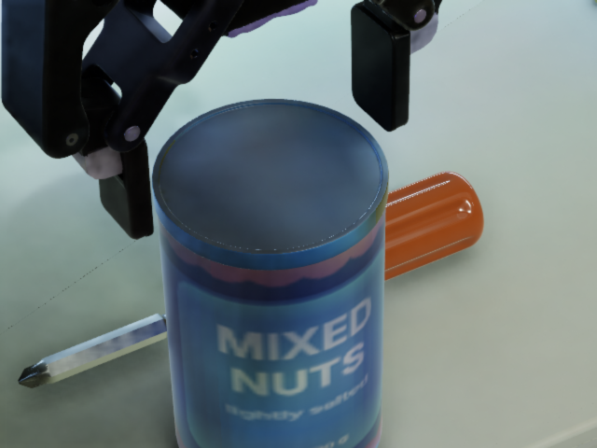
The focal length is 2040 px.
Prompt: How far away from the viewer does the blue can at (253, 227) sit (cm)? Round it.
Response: About 61 centimetres

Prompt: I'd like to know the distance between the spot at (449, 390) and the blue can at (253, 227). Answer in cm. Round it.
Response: About 14 centimetres

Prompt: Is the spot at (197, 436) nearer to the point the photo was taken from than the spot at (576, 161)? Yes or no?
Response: Yes

